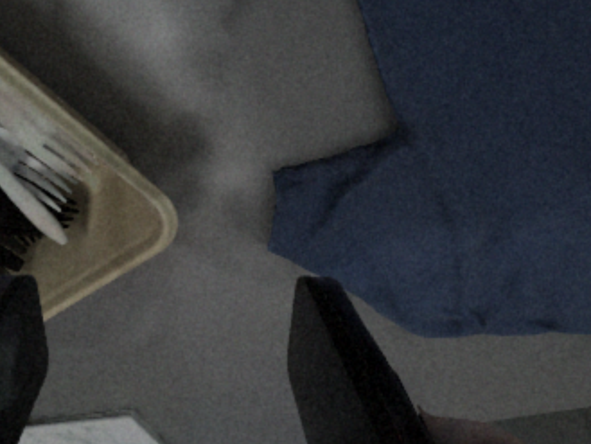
Can you tell me whether the white napkin located at (38, 435) or the spot at pixel (372, 416) is closer to the camera?
The spot at pixel (372, 416) is in front.
Tell me how far into the scene the spot at pixel (2, 320) sits, measured from the camera. In millimetres, please.
Roughly 51 mm.
Looking at this photo, what's the depth of the spot at pixel (13, 378), in millimetres?
About 55 mm.
In terms of depth, which comes first from the camera: the spot at pixel (554, 130) or the spot at pixel (105, 430)?
The spot at pixel (554, 130) is nearer.
The spot at pixel (81, 216) is less than 410 mm from camera, true? (yes/no)
yes
